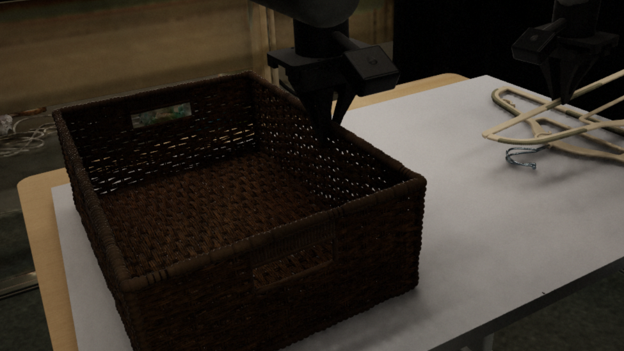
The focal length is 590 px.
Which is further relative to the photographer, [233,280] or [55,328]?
[55,328]

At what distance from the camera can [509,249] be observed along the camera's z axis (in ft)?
2.051

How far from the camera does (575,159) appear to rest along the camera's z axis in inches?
31.41

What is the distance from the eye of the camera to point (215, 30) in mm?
2259

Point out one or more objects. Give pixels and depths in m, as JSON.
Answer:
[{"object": "brown wicker basket", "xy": [184, 304], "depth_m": 0.439}]

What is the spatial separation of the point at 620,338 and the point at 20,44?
6.542 feet

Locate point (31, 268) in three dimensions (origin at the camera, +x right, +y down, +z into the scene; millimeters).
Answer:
(-828, 275, 1732)

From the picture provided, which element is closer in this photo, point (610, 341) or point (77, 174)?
point (77, 174)

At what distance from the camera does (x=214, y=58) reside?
2302 millimetres

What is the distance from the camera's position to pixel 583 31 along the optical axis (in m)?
0.767

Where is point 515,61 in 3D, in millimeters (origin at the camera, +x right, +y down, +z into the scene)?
(738, -412, 2117)

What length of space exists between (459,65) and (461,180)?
1384mm

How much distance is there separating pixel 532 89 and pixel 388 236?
1.732 m

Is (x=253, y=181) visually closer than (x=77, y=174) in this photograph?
No

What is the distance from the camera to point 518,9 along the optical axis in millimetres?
2056

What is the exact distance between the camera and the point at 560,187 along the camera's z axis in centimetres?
73.3

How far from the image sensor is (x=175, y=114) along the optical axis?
253.4 cm

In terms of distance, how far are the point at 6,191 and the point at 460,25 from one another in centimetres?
173.5
